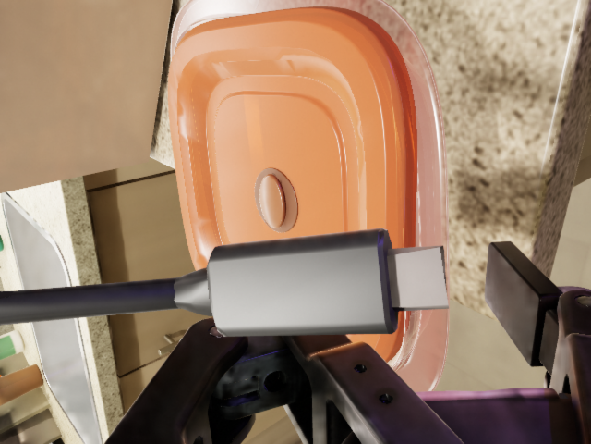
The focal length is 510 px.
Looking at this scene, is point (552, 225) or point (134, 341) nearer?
point (552, 225)

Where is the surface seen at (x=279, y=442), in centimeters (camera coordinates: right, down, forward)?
(-3.9, 53.5, 123.0)

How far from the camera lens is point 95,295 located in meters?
0.076

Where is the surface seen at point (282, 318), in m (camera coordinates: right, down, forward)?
(-0.002, 0.013, 0.070)

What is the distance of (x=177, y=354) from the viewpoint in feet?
0.351

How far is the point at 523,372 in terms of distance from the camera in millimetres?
1214

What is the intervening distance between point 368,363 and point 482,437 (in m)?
0.022

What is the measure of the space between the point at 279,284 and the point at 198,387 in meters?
0.038

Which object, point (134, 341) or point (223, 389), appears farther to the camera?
point (134, 341)

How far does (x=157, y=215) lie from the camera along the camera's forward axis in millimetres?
796

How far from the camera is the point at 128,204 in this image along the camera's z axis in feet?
2.483

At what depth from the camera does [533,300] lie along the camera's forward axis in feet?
0.431

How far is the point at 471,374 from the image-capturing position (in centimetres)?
133.2

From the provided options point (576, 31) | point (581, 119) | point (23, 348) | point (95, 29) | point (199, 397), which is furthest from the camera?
point (23, 348)

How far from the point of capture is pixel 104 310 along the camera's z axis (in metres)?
0.076

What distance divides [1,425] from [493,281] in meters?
1.308

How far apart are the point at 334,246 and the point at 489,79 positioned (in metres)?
0.157
